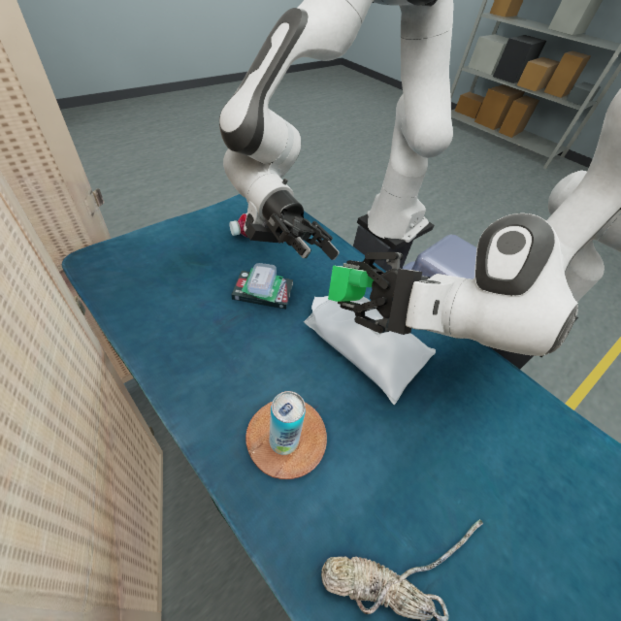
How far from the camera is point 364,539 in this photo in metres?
0.590

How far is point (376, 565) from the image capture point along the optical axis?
0.547 m

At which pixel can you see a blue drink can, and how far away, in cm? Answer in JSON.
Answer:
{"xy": [286, 418], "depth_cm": 55.6}

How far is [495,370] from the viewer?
849mm

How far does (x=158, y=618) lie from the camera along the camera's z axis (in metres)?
1.005

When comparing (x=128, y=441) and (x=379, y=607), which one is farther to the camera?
(x=128, y=441)

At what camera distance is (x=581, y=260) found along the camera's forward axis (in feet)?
2.455

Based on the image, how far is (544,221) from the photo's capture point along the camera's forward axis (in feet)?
1.442

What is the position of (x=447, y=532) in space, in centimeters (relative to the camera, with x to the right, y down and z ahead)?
(23.7, 38.3, 61.0)

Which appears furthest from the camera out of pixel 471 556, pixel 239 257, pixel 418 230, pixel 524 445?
pixel 418 230

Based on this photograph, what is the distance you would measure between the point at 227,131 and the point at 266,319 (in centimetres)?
42.2

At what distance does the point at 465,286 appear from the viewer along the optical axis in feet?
1.594

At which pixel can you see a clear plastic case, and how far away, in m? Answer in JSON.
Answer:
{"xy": [259, 278], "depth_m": 0.883}

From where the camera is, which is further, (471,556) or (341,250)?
(341,250)

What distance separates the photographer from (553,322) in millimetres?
414

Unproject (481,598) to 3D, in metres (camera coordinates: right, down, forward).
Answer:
(0.269, 0.452, 0.554)

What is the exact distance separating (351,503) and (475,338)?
36.8 centimetres

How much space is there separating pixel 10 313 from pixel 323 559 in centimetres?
58.6

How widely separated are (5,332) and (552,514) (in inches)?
36.53
